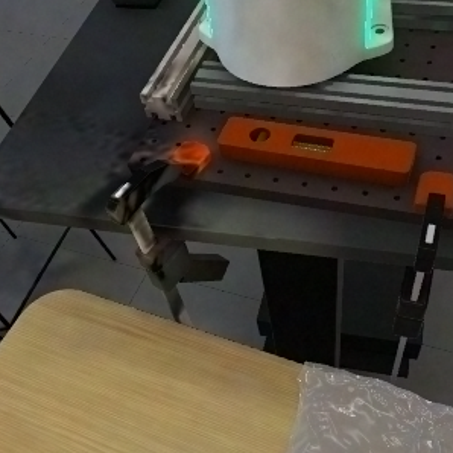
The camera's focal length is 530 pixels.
To grasp the spirit level, what opening width is needed?
approximately 1.5 in

what length is the spirit level
approximately 6.5 in

Can you tell how far the spirit level is from the camera?
approximately 18.1 in

